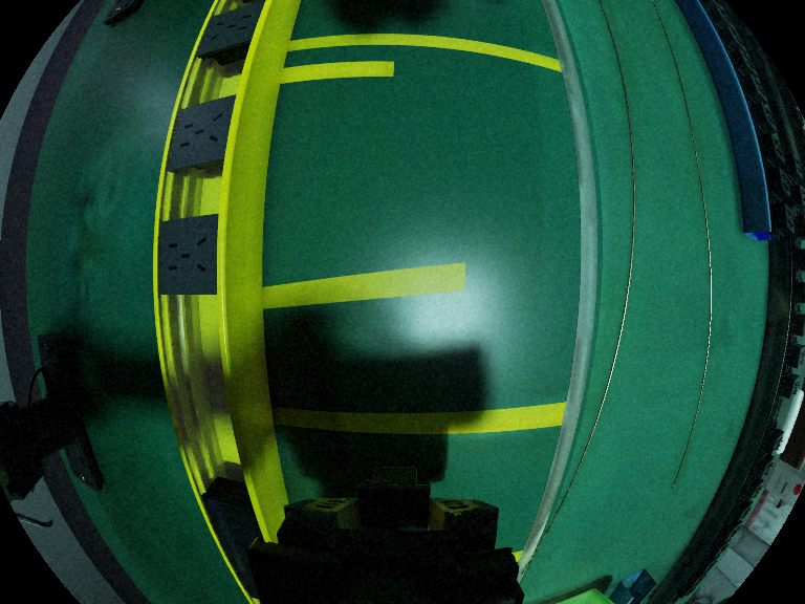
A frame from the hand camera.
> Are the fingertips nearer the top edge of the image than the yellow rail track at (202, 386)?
No.
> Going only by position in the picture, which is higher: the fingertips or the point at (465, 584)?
In the picture, the fingertips appear higher than the point at (465, 584).
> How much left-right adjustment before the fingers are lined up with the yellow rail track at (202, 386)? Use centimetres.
Just about 14.1 centimetres left.
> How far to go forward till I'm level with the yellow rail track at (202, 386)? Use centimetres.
0.7 centimetres.
